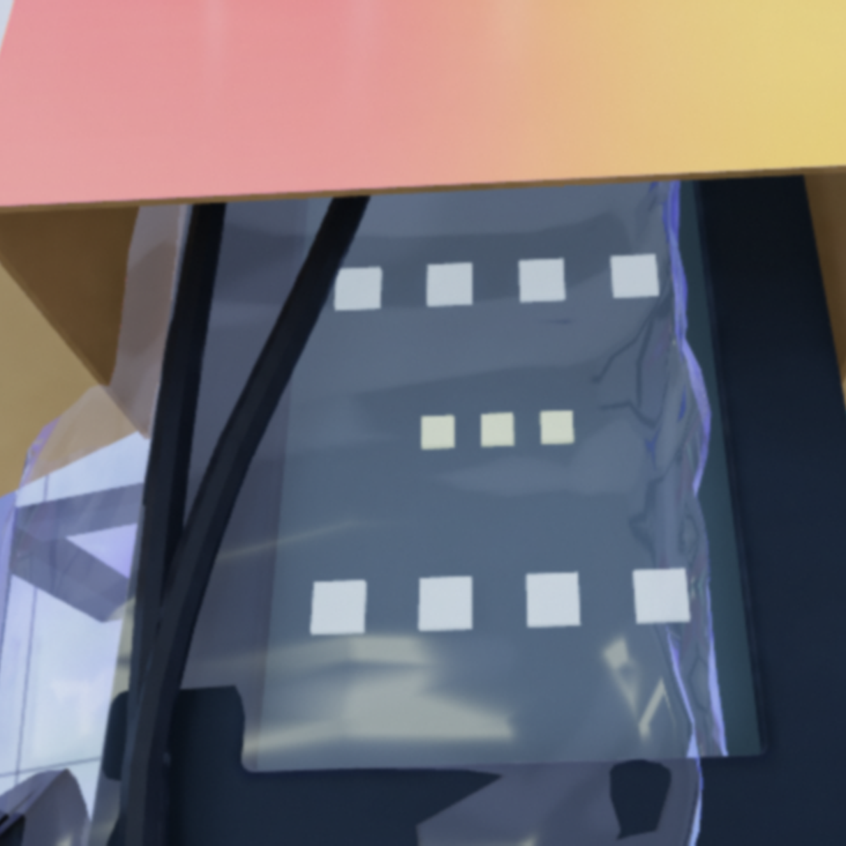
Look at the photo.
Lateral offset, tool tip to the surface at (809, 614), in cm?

right 2.0 cm

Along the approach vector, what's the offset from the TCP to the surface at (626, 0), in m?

0.025 m

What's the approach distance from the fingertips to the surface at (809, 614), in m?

0.007 m

